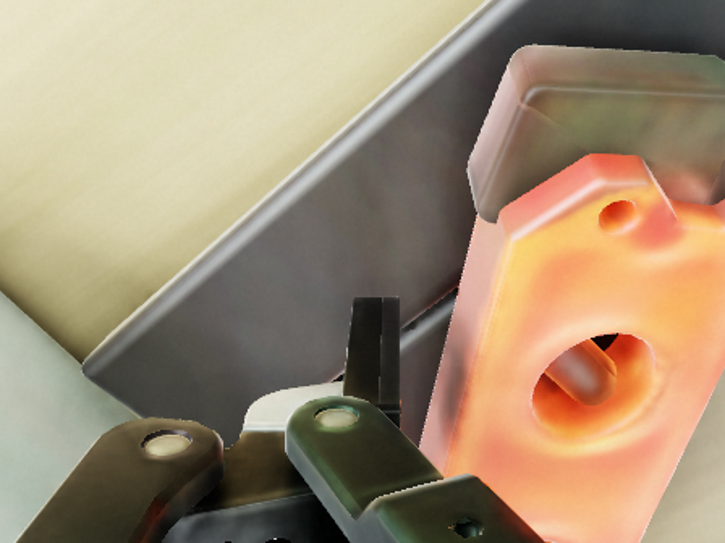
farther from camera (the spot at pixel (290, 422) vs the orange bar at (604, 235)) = orange bar at (604, 235)
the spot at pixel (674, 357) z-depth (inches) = 6.3
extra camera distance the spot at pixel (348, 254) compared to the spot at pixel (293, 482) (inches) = 2.1
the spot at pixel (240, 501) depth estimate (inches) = 4.6
